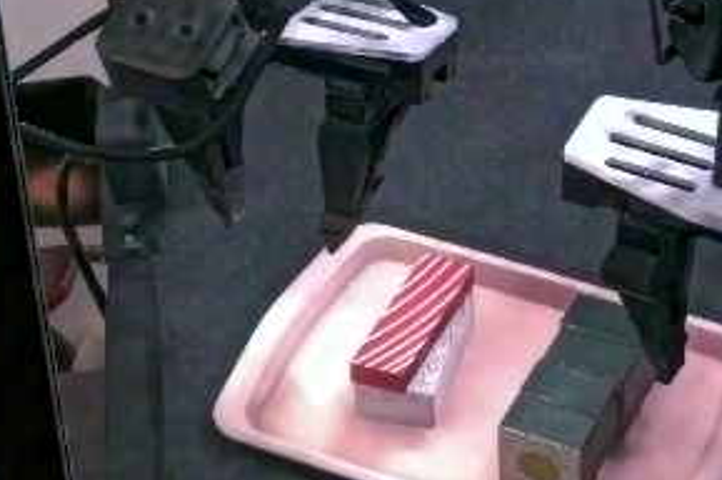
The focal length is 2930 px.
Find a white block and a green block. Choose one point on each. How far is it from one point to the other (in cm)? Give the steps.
White block: pixel (433, 378), depth ~ 128.0 cm
Green block: pixel (610, 361), depth ~ 126.4 cm
Gap in the image plane ~ 7.7 cm
Depth gap = 128.0 - 126.4 = 1.6 cm
Straight-line distance = sqrt(gap in the image plane**2 + depth gap**2) = sqrt(7.7**2 + 1.6**2) = 7.9 cm
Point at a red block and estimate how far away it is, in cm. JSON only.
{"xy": [410, 311], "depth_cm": 129.2}
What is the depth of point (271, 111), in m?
1.451
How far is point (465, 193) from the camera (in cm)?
140.4
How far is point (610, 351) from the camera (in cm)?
126.9
